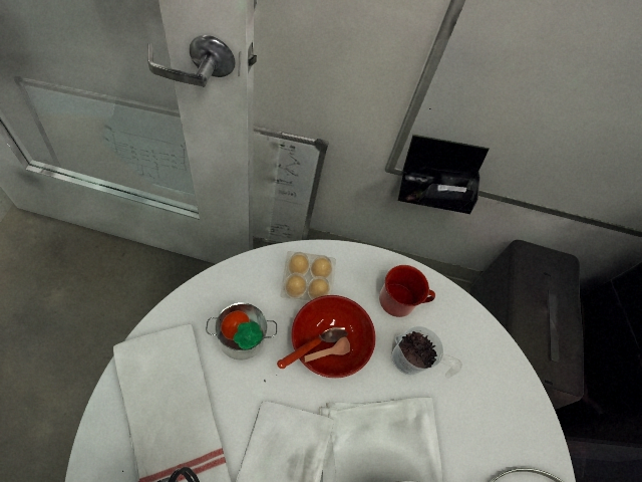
In the real scene, the clear measuring cup seen at [409, 370] and the surface at [11, 284] are separated by 144 centimetres, point to point.
Relative to the camera, the clear measuring cup seen at [409, 370] sits at a depth of 89 centimetres.
The red striped tea towel seen at [179, 412] is at a depth of 84 centimetres.
